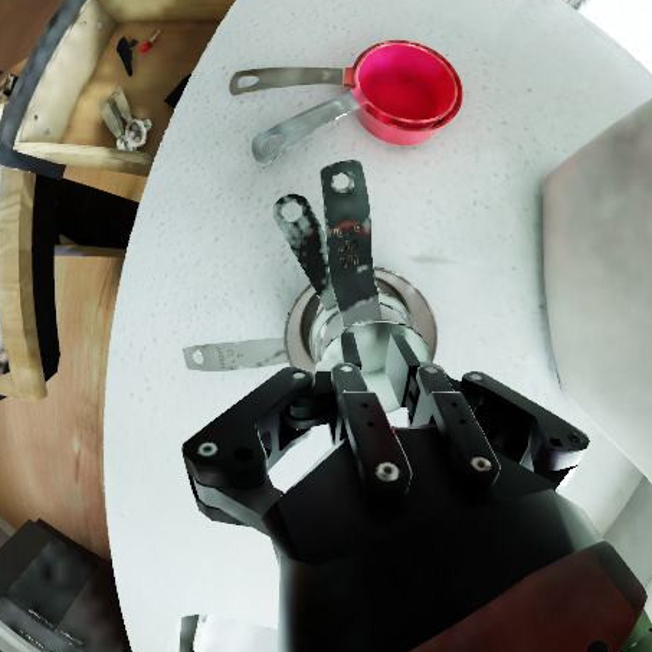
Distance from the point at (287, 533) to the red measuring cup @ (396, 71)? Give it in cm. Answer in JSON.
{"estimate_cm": 26.7}
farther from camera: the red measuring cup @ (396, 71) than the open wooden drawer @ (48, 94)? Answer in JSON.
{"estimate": false}
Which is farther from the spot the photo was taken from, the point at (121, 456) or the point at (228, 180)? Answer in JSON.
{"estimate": "point at (121, 456)"}
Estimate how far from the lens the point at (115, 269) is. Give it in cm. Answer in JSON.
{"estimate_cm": 113.0}
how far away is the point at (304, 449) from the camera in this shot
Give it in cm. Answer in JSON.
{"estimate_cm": 24.9}
